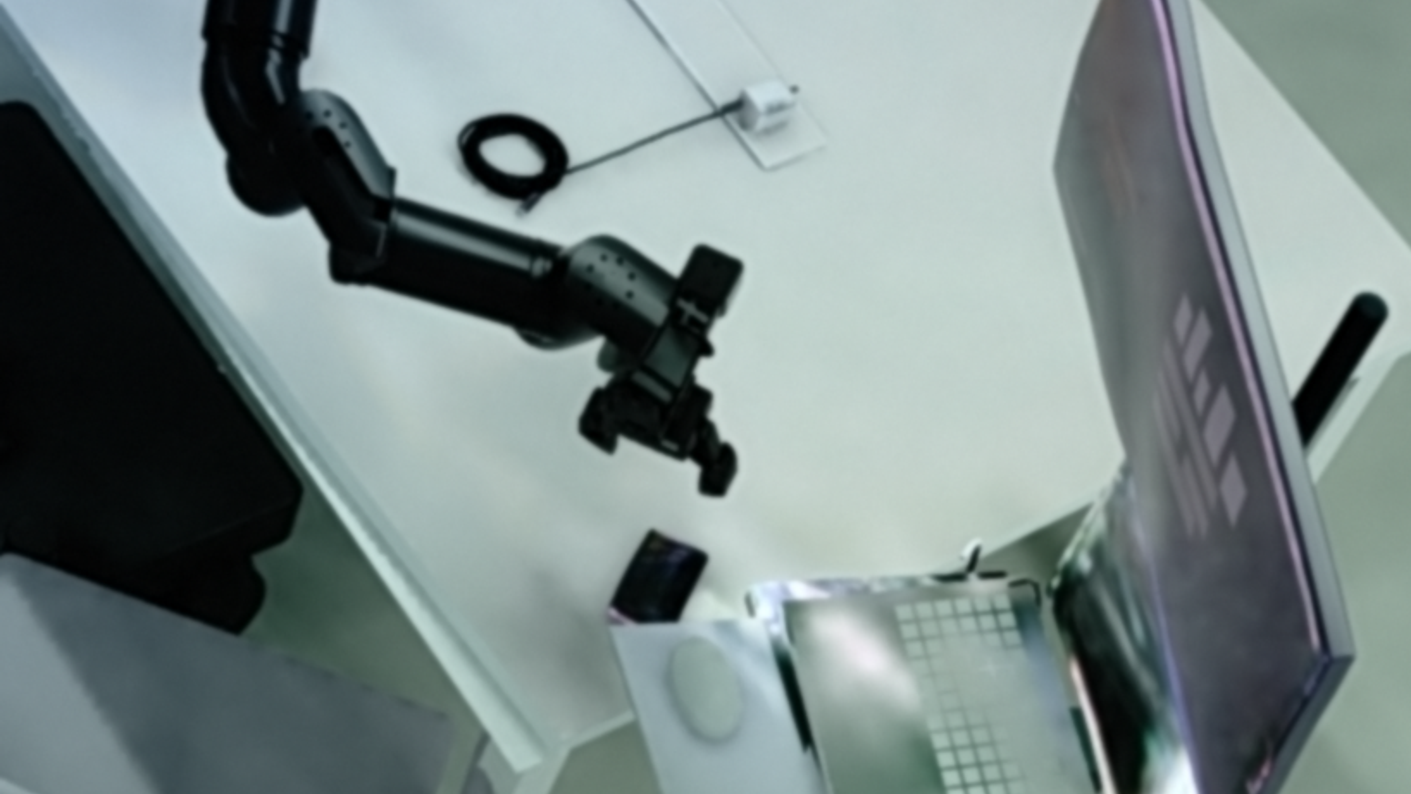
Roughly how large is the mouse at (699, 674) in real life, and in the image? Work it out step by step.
Physical size: about 9.2 cm
Edge pixels: (685, 639), (724, 737)
Size in pixels = sqrt((724 - 685)^2 + (737 - 639)^2) = 105 px
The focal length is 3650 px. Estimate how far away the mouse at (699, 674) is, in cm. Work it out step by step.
Depth = focal length * physical size / size in pixels = 3650 * 9.2 / 105 = 319.8 cm
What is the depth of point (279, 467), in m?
3.766
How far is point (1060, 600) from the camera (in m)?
3.169
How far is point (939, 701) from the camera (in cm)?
309.0
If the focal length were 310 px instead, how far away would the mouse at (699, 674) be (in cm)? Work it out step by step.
Depth = focal length * physical size / size in pixels = 310 * 9.2 / 105 = 27.2 cm
